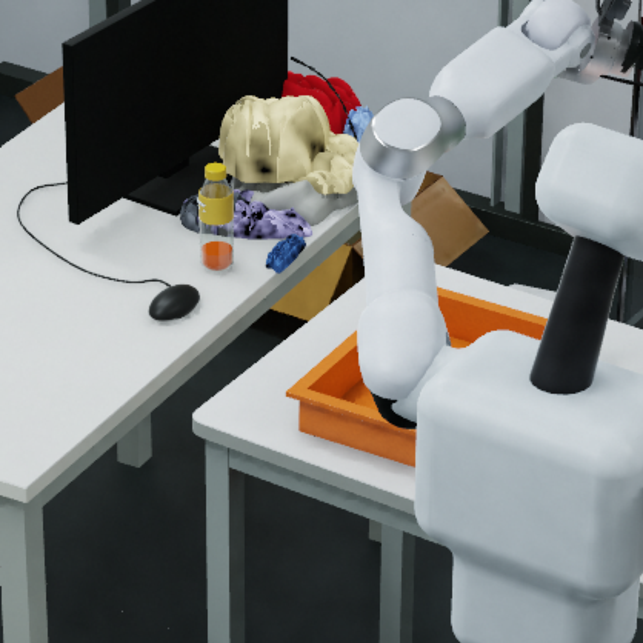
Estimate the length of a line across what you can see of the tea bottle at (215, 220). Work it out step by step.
Real span ≈ 17.4 cm
Opposite edges: (215, 163), (215, 272)
Span in pixels = 272 - 163 = 109 px
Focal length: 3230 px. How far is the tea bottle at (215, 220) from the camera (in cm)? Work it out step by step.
Depth = focal length × real span / span in pixels = 3230 × 17.4 / 109 = 515.6 cm
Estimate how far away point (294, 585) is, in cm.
558.9
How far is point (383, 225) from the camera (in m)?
4.01
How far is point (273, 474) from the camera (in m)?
4.62
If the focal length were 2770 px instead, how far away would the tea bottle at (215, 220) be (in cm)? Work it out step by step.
Depth = focal length × real span / span in pixels = 2770 × 17.4 / 109 = 442.2 cm
